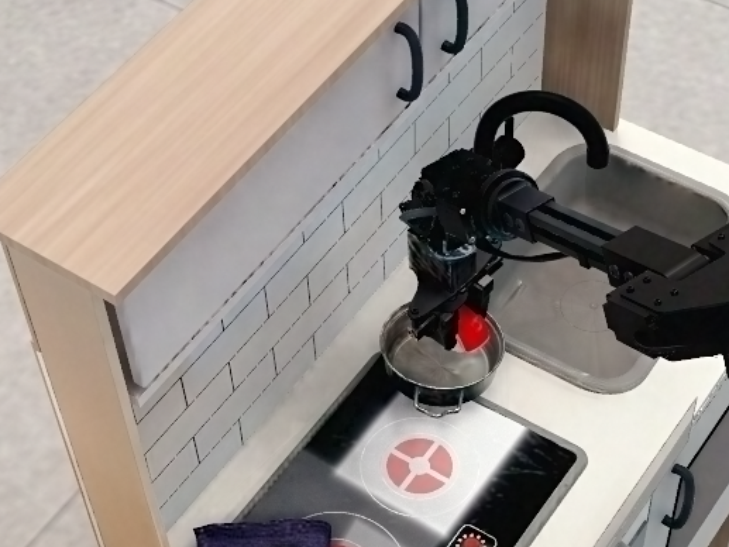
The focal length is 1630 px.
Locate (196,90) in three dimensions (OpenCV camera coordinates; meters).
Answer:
(-0.094, -0.102, 0.909)

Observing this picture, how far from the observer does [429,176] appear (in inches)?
44.74

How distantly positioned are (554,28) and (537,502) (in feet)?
1.432

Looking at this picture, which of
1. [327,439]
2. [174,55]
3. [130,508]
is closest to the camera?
[174,55]

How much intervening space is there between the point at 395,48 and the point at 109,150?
0.768 feet

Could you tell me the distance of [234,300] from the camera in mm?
999

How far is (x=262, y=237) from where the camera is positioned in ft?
3.263

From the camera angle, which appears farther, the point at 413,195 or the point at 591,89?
the point at 591,89

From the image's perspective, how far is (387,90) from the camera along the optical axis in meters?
1.054

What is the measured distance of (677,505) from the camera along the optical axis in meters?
1.429

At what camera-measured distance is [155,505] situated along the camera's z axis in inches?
40.53

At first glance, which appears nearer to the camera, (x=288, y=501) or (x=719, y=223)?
(x=288, y=501)

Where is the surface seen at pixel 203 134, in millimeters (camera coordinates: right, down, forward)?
(-88, -76, 887)

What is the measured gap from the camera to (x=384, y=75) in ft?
3.415

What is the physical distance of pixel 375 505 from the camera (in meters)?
1.230

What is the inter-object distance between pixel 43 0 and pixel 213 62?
182.3 cm

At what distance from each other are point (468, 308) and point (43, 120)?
1369 millimetres
